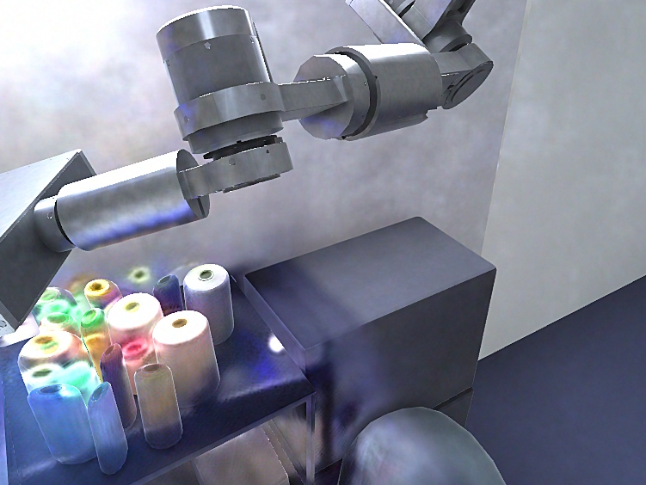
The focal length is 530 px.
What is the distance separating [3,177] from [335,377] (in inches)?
20.25

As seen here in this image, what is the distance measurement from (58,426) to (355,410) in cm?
45.6

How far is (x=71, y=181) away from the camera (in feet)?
1.301

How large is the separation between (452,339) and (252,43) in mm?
706

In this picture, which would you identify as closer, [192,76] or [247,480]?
[192,76]

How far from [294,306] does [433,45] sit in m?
0.421

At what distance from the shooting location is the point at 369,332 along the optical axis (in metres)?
0.772

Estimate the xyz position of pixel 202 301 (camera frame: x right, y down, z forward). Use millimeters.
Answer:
(-148, 72, 653)

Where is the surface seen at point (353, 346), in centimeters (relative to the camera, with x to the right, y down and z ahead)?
(4.3, 15.1, 76.7)

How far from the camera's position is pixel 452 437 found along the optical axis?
89.6cm

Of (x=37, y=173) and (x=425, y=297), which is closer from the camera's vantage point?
(x=37, y=173)

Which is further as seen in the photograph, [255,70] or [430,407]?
[430,407]

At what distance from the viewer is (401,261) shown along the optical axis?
35.06 inches

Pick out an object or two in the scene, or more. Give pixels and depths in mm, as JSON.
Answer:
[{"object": "tan thread cone", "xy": [157, 388], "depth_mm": 537}, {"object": "blue thread cone", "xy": [52, 401], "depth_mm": 509}, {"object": "cream thread cone", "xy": [186, 355], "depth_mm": 584}]

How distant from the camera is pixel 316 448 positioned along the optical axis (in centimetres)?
83.5

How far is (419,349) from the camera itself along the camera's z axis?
2.839ft

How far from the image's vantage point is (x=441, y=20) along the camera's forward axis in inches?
20.40

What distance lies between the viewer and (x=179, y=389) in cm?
60.0
